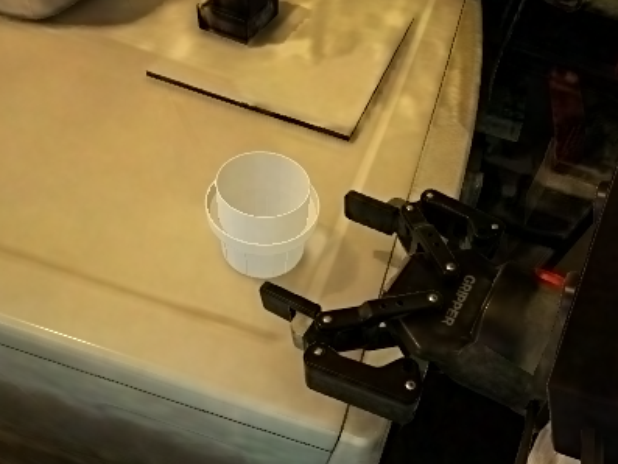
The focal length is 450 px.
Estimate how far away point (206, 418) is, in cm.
30.3
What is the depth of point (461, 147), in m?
0.448
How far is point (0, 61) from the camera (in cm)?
39.7
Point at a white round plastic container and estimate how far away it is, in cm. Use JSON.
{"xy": [248, 192], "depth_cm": 32.2}
